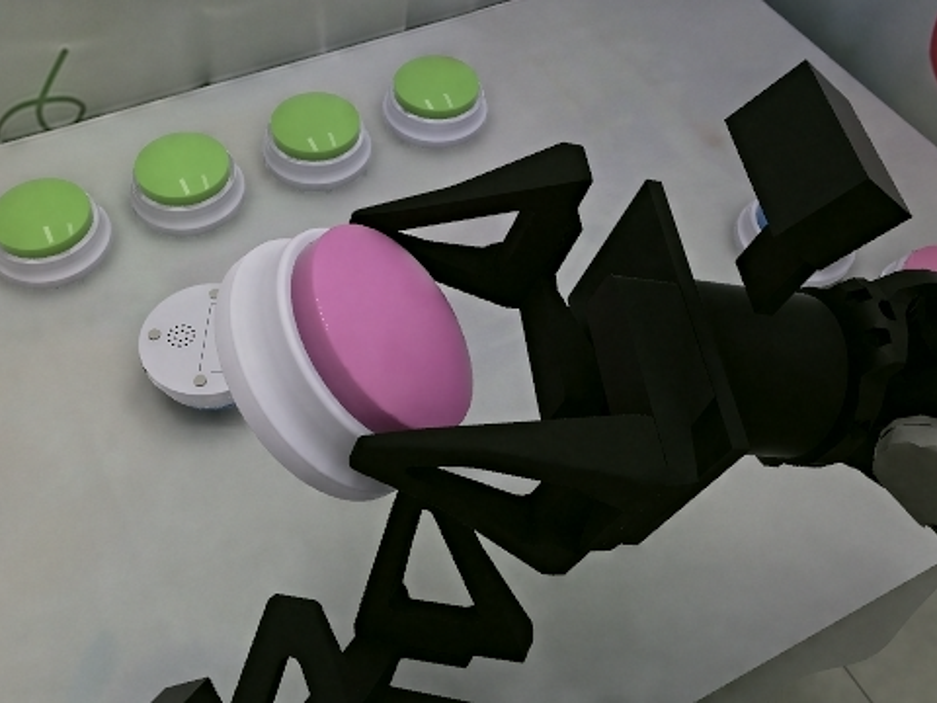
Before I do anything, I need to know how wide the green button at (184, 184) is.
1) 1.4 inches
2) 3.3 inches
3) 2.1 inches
2)

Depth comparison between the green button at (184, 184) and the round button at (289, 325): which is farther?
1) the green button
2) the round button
1)

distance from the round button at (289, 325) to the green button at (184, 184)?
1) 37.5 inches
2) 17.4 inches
2)

